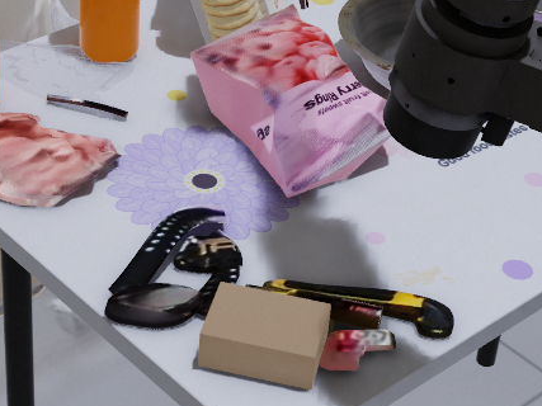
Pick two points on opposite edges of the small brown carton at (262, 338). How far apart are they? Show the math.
True size: about 6.8 cm
Endpoints: (254, 378), (272, 292)
Size in the image = sqrt((272 - 254)^2 + (378 - 292)^2) = 88 px
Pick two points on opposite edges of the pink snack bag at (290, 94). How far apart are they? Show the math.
True size: about 11.4 cm
Endpoints: (241, 139), (338, 53)
Size in the image = sqrt((338 - 241)^2 + (139 - 53)^2) = 130 px
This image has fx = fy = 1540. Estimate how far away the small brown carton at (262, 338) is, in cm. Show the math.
Depth = focal length * true size / size in the image = 1540 * 6.8 / 88 = 119.0 cm
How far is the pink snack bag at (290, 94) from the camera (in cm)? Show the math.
Depth = focal length * true size / size in the image = 1540 * 11.4 / 130 = 135.0 cm
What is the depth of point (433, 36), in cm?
95.2
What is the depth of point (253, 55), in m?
1.35
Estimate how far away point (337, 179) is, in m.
1.31
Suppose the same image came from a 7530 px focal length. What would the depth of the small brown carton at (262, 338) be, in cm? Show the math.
Depth = focal length * true size / size in the image = 7530 * 6.8 / 88 = 581.9 cm
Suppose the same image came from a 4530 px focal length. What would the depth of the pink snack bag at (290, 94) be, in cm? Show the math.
Depth = focal length * true size / size in the image = 4530 * 11.4 / 130 = 397.2 cm
